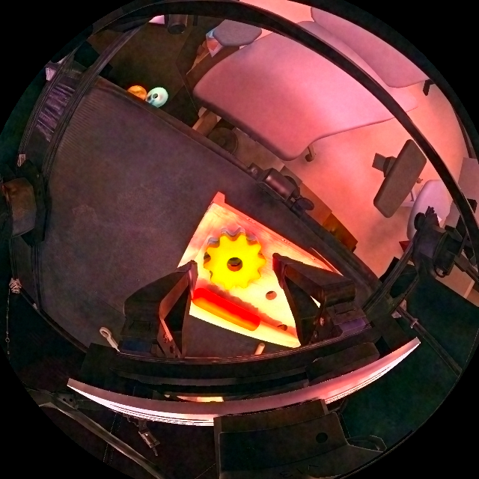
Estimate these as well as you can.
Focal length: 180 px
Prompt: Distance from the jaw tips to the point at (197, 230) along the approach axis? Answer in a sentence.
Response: For the fingertips to be even with the point at (197, 230), the arm must advance 2.2 centimetres.

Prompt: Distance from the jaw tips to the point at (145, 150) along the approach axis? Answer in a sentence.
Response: For the fingertips to be even with the point at (145, 150), the arm must advance 16.8 centimetres.

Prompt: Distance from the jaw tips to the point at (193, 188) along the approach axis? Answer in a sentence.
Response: For the fingertips to be even with the point at (193, 188), the arm must advance 15.4 centimetres.

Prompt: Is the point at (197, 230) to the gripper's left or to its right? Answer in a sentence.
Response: The point at (197, 230) is positioned to the gripper's left.

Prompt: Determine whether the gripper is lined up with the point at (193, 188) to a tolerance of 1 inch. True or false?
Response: false

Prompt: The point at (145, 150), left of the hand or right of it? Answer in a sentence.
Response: The point at (145, 150) lies to the gripper's left.

